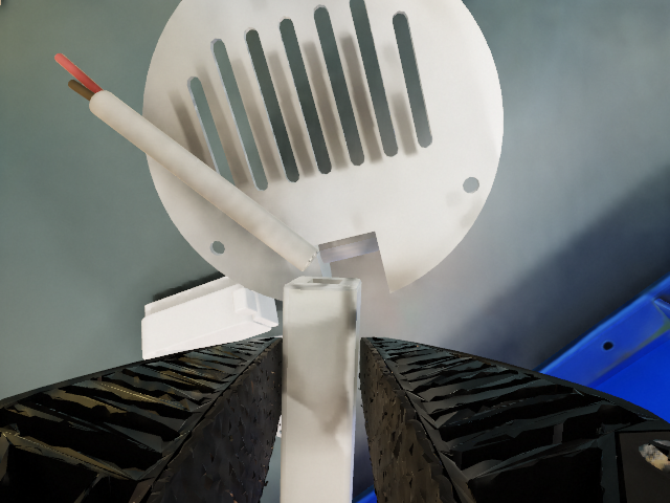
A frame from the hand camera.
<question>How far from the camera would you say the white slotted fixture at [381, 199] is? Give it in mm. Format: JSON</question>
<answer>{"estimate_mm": 80}</answer>
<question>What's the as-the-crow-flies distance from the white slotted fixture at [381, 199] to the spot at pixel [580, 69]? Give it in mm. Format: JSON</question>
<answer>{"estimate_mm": 152}</answer>
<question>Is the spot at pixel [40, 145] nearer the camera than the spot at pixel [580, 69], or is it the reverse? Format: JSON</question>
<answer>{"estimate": "spot at pixel [580, 69]"}</answer>
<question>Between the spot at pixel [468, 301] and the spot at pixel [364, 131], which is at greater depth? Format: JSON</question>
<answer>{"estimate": "spot at pixel [468, 301]"}</answer>
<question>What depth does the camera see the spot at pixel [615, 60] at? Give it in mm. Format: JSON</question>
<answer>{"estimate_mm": 167}</answer>
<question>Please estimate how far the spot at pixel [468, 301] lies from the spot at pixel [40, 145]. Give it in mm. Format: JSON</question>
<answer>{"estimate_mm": 245}</answer>
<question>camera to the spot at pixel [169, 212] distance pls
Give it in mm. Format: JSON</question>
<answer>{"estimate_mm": 83}</answer>
